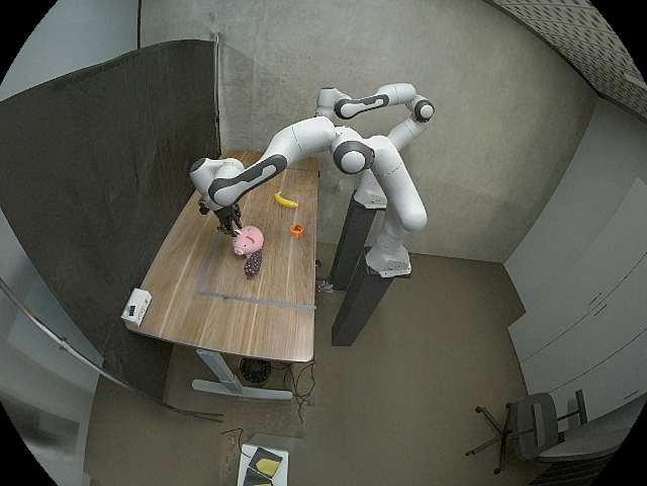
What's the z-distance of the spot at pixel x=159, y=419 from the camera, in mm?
1053
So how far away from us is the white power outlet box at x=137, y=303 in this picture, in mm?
725
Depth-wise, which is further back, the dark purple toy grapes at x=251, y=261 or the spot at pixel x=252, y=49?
spot at pixel x=252, y=49
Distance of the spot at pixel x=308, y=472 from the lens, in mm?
1029
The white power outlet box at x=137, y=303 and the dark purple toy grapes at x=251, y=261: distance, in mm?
488
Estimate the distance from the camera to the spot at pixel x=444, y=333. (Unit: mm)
1867
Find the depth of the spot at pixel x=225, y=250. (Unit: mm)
1043
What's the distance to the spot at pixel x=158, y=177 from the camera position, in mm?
915
